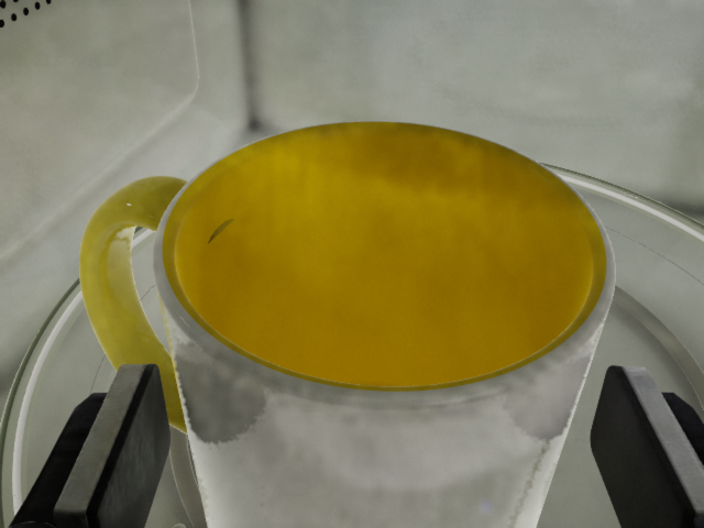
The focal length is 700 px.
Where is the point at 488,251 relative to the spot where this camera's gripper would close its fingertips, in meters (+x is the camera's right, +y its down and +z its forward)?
(0.027, -0.024, 0.013)

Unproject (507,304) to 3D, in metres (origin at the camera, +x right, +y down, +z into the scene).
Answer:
(0.037, 0.009, 0.166)

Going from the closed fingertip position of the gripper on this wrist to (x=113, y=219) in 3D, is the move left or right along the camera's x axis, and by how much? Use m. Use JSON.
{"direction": "left", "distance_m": 0.056}

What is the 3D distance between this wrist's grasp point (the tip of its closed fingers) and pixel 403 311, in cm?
4.1

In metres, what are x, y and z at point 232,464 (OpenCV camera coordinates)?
(-0.020, 0.034, 0.120)

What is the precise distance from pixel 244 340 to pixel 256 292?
0.013 m

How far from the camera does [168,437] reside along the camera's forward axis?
0.142m

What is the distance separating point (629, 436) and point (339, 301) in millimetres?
86

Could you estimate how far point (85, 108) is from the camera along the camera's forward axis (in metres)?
0.240

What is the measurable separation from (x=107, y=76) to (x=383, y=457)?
0.638ft

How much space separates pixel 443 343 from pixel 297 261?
47mm

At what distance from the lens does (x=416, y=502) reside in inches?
4.40

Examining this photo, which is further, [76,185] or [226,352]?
[76,185]

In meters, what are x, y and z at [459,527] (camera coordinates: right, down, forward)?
(0.018, 0.045, 0.120)

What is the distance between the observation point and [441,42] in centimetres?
31.4

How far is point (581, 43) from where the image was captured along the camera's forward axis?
29.4 cm

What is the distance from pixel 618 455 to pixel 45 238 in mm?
195

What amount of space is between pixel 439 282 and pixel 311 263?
0.108 feet

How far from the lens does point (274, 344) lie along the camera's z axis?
0.610ft

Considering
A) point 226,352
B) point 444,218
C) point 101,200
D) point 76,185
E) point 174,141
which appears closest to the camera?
point 226,352

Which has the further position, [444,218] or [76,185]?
[76,185]

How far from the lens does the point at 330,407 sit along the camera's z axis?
0.098 metres

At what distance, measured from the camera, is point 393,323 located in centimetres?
19.4

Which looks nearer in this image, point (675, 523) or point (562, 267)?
point (675, 523)

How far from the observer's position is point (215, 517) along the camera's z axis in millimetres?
144

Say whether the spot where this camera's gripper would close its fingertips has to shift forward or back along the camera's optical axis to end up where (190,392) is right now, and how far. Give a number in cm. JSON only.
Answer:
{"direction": "back", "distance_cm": 3.2}

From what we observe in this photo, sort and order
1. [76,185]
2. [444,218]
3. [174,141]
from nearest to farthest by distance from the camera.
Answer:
[444,218] < [76,185] < [174,141]
